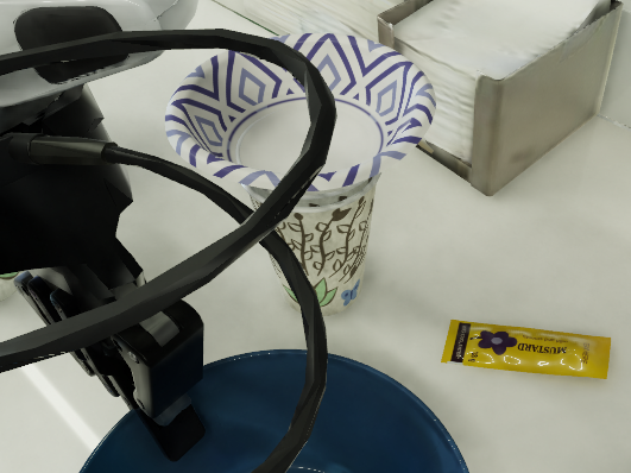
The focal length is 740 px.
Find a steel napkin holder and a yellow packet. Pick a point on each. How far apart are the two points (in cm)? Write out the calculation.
Steel napkin holder: pixel (508, 147), depth ≈ 57.5 cm
Yellow packet: pixel (475, 339), depth ≈ 48.5 cm
Offset across the image ≈ 13.9 cm
Depth offset = 57.5 − 48.5 = 9.0 cm
Total distance = √(offset across the image² + depth offset²) = √(13.9² + 9.0²) = 16.6 cm
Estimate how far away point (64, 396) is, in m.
0.462
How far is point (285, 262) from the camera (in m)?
0.199
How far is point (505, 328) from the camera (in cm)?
49.5
